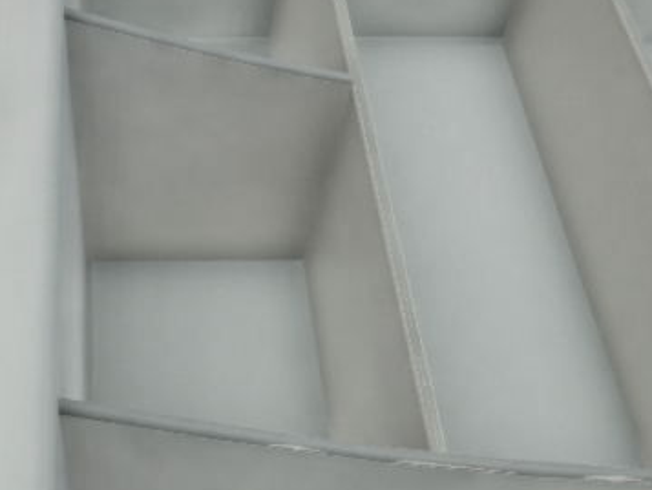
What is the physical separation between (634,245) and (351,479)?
0.251ft

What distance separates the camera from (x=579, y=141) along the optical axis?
19.5cm

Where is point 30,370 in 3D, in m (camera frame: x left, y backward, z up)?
(0.027, -0.096, -0.012)

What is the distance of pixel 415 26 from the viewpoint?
223 millimetres

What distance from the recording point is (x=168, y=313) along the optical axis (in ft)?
0.566

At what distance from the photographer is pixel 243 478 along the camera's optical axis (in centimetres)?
11.5

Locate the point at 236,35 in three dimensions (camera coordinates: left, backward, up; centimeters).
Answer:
(1.8, -21.6, 4.2)

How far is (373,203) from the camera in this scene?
143 millimetres

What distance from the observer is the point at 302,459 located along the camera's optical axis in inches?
4.47

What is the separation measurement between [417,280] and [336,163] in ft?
0.108

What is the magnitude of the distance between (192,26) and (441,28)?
0.049 meters

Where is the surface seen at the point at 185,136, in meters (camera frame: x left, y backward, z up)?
(0.021, -0.157, 0.016)

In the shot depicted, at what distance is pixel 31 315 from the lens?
0.100m

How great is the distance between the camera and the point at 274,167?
0.543 feet

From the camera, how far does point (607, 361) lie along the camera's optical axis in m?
0.183
